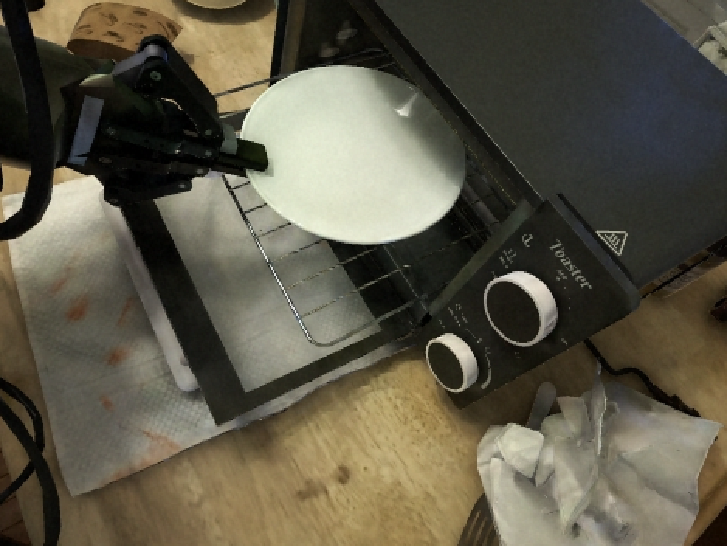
Going straight from the white crumpled paper towel at (555, 494) to the white plate at (374, 162) covers 28.0 cm.
Measured from the camera, the white crumpled paper towel at (555, 494) is 32.5 cm away.
Of the spot at pixel (609, 115) and the fork at (482, 501), the one in front from the camera's view is the spot at pixel (609, 115).
The nearer to the camera, of the spot at pixel (53, 78) and the spot at pixel (347, 441), is the spot at pixel (53, 78).
